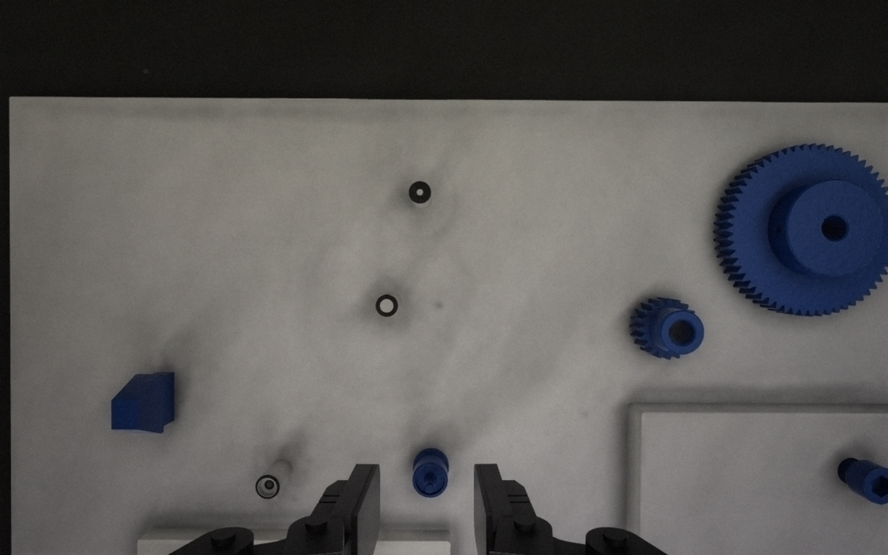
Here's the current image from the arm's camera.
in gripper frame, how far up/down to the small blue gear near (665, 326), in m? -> up by 0.050 m
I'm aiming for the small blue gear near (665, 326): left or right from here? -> right
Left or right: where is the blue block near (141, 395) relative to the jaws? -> left
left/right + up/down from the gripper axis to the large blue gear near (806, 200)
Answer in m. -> right by 0.127 m, then up by 0.092 m
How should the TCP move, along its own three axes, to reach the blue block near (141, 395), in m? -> left by 0.095 m, then up by 0.028 m, then forward by 0.019 m
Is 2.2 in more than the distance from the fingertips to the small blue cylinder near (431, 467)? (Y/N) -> Y
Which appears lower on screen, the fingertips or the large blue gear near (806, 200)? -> the fingertips
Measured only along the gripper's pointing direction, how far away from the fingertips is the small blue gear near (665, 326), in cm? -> roughly 2.2 cm
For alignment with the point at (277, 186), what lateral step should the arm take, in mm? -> left by 57 mm
